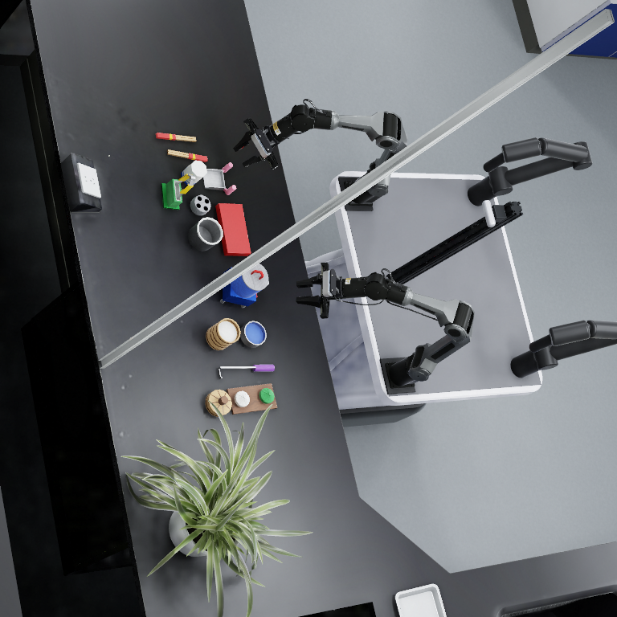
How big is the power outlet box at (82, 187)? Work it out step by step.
True span ≈ 16.3 cm
Edges: (76, 154), (87, 212)
Apparent span = √((87 - 76)² + (212 - 154)²) = 59 px
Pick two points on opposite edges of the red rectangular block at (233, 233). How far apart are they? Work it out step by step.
True span ≈ 15.9 cm
Edges: (228, 204), (238, 256)
Apparent span = √((238 - 228)² + (256 - 204)²) = 53 px
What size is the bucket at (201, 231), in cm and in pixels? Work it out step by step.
True span ≈ 10.0 cm
Edges: (191, 244), (219, 224)
Apparent span = √((219 - 191)² + (244 - 224)²) = 34 px
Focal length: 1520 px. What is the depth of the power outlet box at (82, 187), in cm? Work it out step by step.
Depth = focal length × true span / apparent span = 1520 × 16.3 / 59 = 419.9 cm
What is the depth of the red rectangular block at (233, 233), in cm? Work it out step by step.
Depth = focal length × true span / apparent span = 1520 × 15.9 / 53 = 456.0 cm
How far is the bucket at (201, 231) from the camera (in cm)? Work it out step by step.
Depth = focal length × true span / apparent span = 1520 × 10.0 / 34 = 447.1 cm
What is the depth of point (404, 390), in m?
4.61
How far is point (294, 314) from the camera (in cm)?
448.7
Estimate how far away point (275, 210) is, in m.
4.58
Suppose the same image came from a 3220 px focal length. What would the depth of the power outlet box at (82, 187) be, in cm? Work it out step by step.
Depth = focal length × true span / apparent span = 3220 × 16.3 / 59 = 889.6 cm
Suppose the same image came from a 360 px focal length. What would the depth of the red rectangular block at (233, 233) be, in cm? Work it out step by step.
Depth = focal length × true span / apparent span = 360 × 15.9 / 53 = 108.0 cm
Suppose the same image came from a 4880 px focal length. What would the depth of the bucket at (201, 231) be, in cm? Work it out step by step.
Depth = focal length × true span / apparent span = 4880 × 10.0 / 34 = 1435.3 cm
